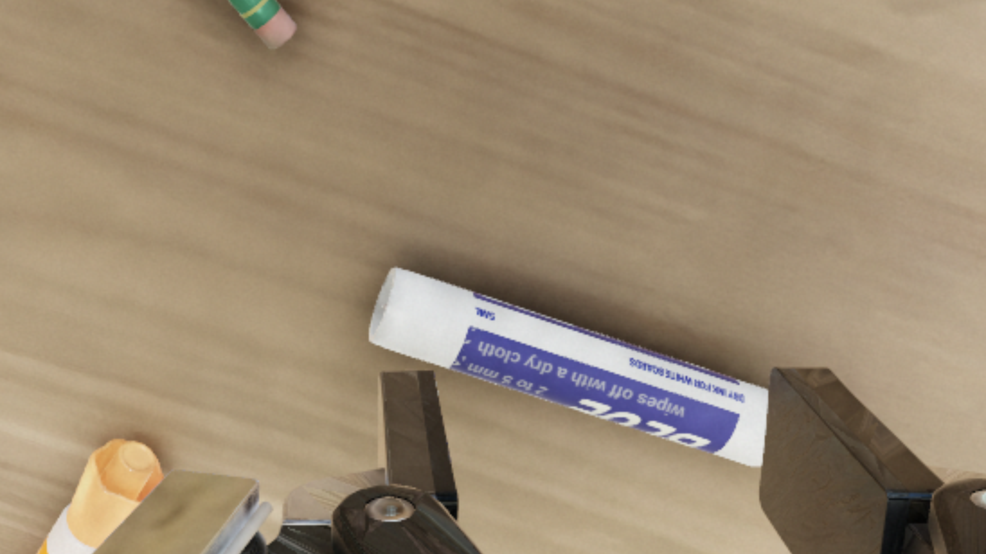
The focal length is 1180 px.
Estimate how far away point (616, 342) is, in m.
0.26
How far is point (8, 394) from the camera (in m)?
0.29
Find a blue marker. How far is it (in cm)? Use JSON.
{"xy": [711, 418], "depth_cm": 25.3}
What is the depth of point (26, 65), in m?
0.24
